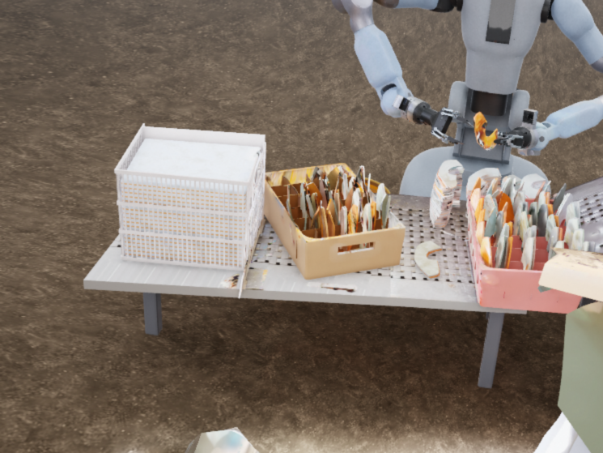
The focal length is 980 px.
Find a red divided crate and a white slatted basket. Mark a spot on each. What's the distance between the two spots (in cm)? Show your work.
Red divided crate: at (524, 255), depth ≈ 272.8 cm
White slatted basket: at (123, 161), depth ≈ 269.7 cm
Offset in the image plane ≈ 113.8 cm
Depth offset = 272.8 − 269.7 = 3.1 cm
Distance = √(offset in the image plane² + depth offset²) = √(113.8² + 3.1²) = 113.8 cm
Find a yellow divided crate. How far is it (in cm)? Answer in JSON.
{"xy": [363, 237], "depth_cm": 278.3}
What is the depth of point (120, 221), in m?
2.726
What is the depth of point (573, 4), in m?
3.138
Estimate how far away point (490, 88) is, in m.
3.271
